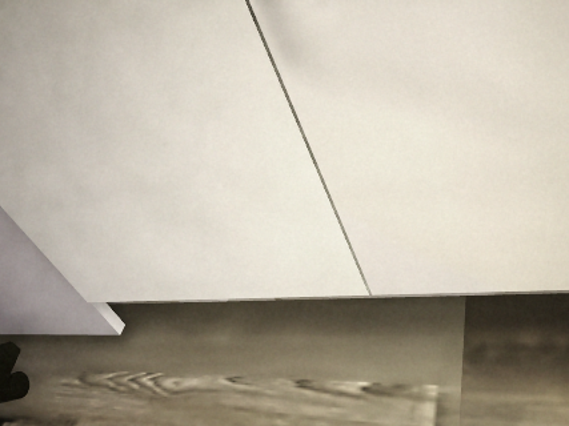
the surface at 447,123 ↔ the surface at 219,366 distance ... 474mm
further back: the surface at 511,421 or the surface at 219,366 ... The surface at 219,366
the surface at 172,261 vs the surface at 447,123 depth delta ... 232mm
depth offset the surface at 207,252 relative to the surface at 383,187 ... 138mm
